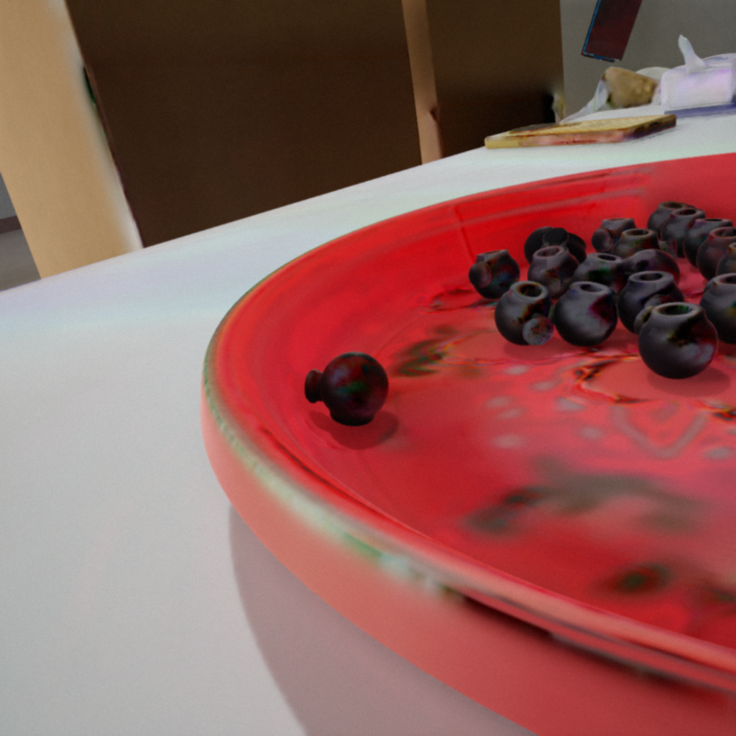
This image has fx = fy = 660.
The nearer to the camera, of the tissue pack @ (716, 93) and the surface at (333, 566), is the surface at (333, 566).
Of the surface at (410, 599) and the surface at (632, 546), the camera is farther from the surface at (632, 546).
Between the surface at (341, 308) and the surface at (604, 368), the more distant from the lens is the surface at (341, 308).
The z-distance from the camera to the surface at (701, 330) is 14.3 cm.
